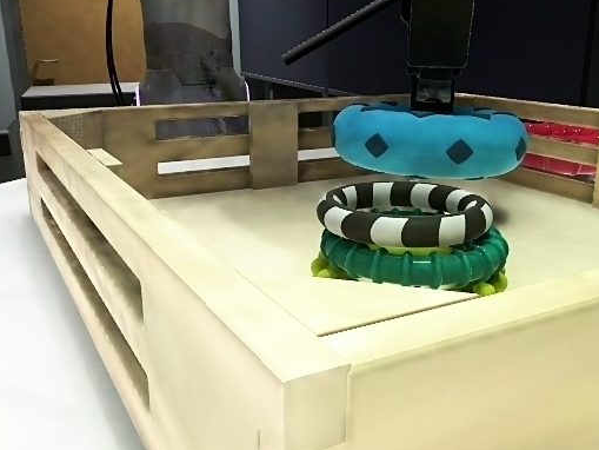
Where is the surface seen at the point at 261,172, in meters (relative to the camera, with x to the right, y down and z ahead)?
(-0.023, -0.032, 0.379)

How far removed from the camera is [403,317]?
0.273 feet

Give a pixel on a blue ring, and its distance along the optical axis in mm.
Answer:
(460, 146), 270 mm

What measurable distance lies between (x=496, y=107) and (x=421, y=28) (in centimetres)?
13.3

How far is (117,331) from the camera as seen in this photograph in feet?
0.56

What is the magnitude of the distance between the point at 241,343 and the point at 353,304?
0.72 inches

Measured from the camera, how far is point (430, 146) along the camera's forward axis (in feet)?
0.89

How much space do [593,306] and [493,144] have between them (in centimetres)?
19.7

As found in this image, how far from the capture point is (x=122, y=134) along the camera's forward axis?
1.116 ft

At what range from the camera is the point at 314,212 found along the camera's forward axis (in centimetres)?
33.0

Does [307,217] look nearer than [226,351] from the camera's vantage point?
No

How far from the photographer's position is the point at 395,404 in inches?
2.95

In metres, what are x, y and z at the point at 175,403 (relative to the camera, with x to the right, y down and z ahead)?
(-0.021, 0.031, 0.109)

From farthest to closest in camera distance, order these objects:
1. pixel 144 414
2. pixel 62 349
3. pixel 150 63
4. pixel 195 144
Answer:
pixel 150 63, pixel 195 144, pixel 62 349, pixel 144 414

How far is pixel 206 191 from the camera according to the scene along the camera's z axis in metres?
0.37

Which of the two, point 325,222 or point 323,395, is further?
point 325,222

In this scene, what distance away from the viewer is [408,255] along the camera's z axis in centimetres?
19.0

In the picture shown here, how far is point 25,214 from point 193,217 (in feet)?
0.30
